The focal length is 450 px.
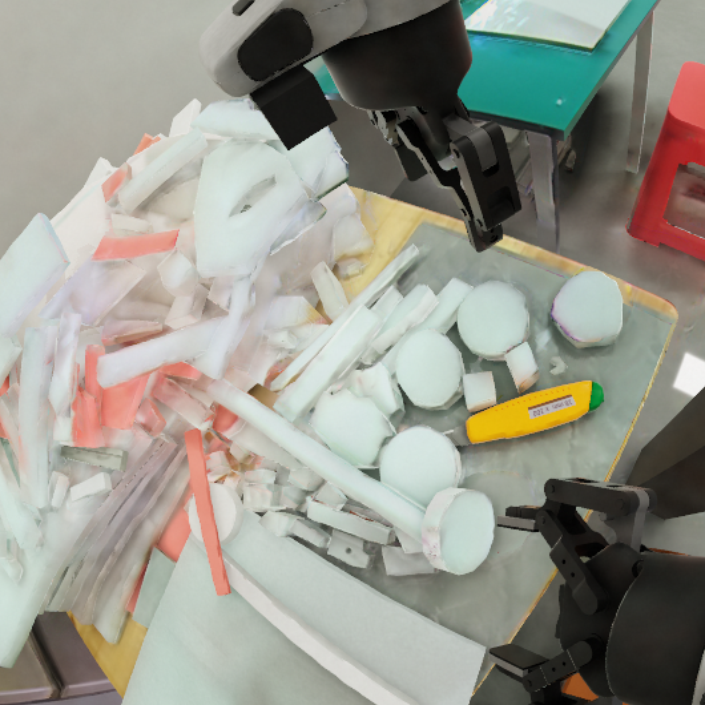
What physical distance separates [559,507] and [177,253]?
1.463ft

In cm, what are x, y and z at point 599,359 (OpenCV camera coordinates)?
(26.0, 0.7, 42.5)

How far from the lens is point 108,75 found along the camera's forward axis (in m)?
0.72

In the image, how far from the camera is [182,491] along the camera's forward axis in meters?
0.56

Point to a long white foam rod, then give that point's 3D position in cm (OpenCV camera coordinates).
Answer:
(301, 448), at (-5.2, 9.5, 43.8)

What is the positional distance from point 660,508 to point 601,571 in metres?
0.88

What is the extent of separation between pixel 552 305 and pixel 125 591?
672 mm

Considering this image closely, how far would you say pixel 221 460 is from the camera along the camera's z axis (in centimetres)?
52.4

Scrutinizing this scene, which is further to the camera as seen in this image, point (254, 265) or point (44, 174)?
point (44, 174)

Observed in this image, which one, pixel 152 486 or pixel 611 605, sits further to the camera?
pixel 152 486

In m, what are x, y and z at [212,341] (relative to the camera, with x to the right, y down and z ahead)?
(-0.149, -0.012, 0.462)

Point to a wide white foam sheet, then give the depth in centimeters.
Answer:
(448, 659), 35.0 centimeters

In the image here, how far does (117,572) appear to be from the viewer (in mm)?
528

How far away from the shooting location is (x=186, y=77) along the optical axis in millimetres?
862

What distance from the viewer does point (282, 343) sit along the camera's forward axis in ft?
1.69

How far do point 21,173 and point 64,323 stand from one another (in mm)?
558

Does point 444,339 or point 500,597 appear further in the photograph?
point 444,339

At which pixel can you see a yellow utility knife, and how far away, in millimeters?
[563,407], 404 millimeters

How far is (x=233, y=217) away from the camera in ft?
1.54

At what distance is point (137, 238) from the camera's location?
456mm
